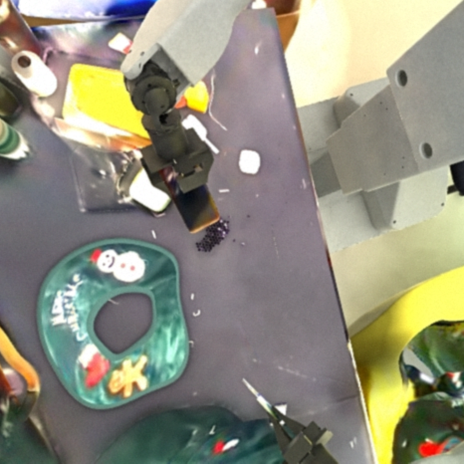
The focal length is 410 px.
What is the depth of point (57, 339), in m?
0.790
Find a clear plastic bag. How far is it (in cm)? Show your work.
Position in the image: (99, 160)
Edge pixels: (95, 132), (95, 212)
Apparent size = 212 − 132 = 80 px
Actual size ≈ 15.6 cm
Depth = focal length × actual size ÷ apparent size = 410 × 15.6 ÷ 80 = 80.0 cm
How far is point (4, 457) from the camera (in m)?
0.713
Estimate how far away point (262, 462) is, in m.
0.821
